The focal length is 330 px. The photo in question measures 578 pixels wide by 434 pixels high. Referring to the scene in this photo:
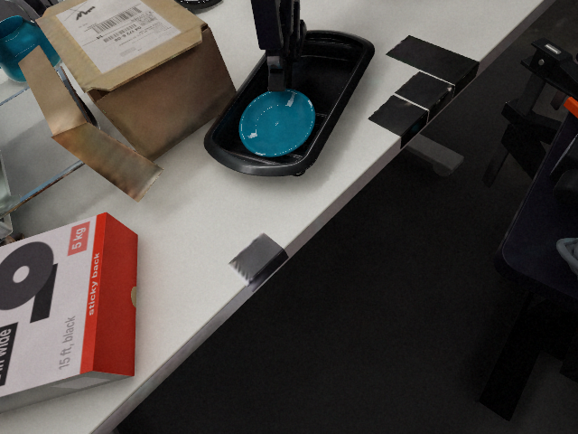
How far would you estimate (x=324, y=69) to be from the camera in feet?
1.54

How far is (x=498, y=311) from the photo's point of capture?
3.154 feet

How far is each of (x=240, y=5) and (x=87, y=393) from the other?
63.8cm

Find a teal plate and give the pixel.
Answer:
(272, 127)

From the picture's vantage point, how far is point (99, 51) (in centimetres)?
39.4

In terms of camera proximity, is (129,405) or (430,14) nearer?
(129,405)

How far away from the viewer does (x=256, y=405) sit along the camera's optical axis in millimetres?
982

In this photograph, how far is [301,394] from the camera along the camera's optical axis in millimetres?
970

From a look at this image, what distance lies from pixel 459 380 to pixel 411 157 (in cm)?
77.2

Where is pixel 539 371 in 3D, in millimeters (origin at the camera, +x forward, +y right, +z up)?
(873, 657, -404)

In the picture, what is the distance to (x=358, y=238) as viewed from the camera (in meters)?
1.17

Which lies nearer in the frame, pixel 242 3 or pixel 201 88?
pixel 201 88

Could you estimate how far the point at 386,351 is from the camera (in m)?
0.97

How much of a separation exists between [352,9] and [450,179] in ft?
2.79

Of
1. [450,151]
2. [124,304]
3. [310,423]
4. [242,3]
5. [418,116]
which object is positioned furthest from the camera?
[450,151]

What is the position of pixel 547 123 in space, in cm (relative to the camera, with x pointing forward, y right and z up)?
(37.9, 29.5, 10.7)

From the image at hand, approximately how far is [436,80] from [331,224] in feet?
2.72

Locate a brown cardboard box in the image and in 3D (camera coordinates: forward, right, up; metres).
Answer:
(136, 60), at (0.371, -0.170, 0.175)

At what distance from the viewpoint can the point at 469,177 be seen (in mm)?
1189
